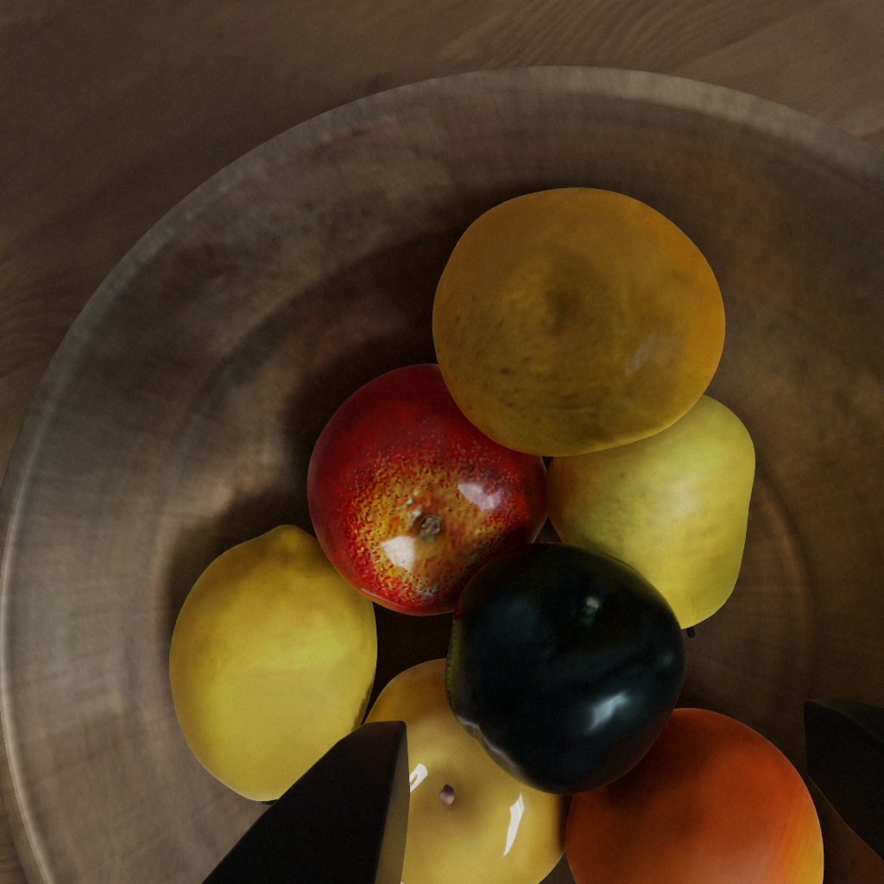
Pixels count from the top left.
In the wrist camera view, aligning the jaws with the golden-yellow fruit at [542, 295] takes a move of 9 mm left and 99 mm up.
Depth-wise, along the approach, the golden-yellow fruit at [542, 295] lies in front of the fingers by 36 mm.
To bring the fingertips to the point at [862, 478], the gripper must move 89 mm right, 52 mm up and 75 mm forward.
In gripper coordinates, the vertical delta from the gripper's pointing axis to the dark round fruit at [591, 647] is 13 mm up.
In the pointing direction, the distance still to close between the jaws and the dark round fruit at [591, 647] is 38 mm.
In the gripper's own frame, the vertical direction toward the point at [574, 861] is down.
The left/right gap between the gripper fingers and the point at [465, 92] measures 28 mm left.
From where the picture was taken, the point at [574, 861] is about 211 mm away.
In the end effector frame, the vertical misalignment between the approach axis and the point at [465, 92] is 151 mm up.
